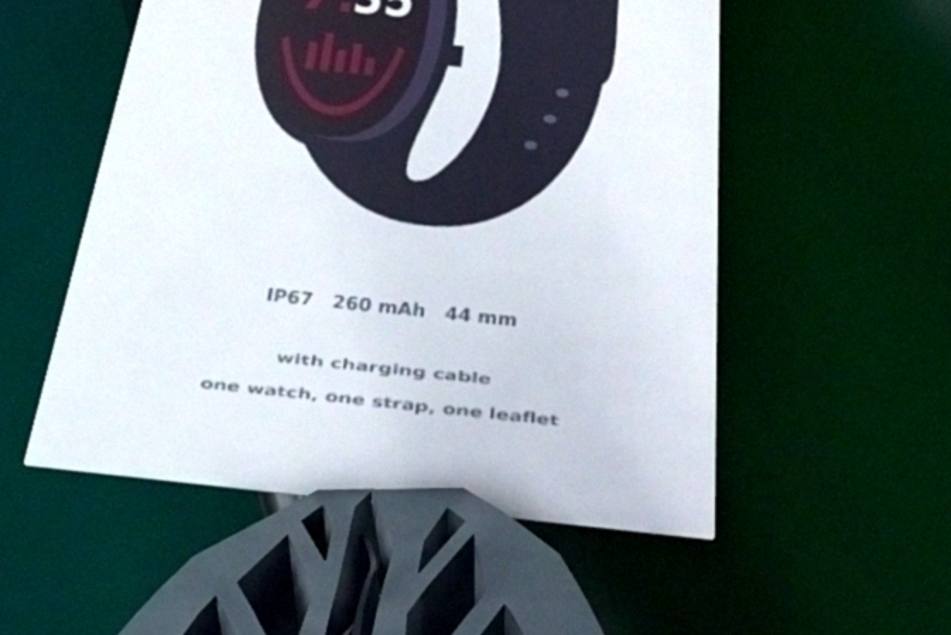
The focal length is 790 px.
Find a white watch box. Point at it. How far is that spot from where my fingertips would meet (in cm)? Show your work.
Where the fingertips would meet: at (392, 513), depth ≈ 12.3 cm
White watch box: at (524, 38), depth ≈ 13.3 cm
Forward = object depth - fingertip depth = 13.3 - 12.3 = 1.0 cm
Right of the fingertips ≈ 2.1 cm
Down from the fingertips ≈ -7.7 cm
Straight-line distance = sqrt(forward^2 + right^2 + down^2) = sqrt(1.0^2 + 2.1^2 + (-7.7)^2) = 8.0 cm
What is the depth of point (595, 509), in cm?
11.1
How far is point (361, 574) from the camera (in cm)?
11.0
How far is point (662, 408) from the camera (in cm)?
11.6
